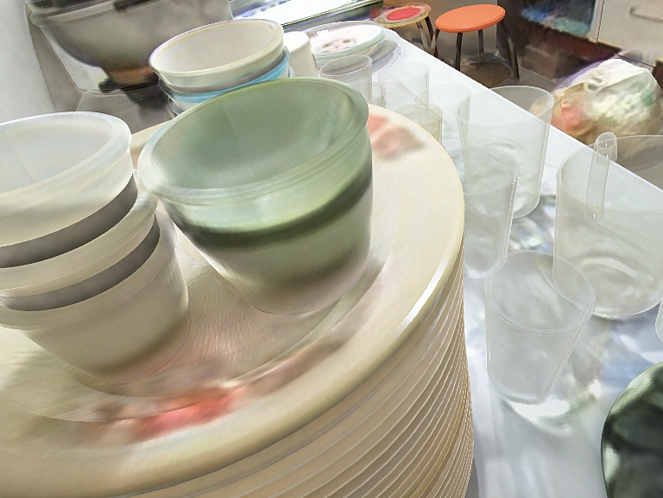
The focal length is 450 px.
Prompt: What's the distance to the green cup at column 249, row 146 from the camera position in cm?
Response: Its depth is about 16.1 cm.

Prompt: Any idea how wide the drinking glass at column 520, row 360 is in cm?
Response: Somewhere near 5.1 cm.

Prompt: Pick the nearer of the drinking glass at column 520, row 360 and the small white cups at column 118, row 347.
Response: The small white cups is in front.

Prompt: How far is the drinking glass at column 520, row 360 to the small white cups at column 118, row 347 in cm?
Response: Close to 20.0 cm.

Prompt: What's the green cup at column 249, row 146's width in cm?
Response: 6.1 cm

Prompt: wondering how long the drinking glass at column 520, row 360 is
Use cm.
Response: About 8.8 cm.

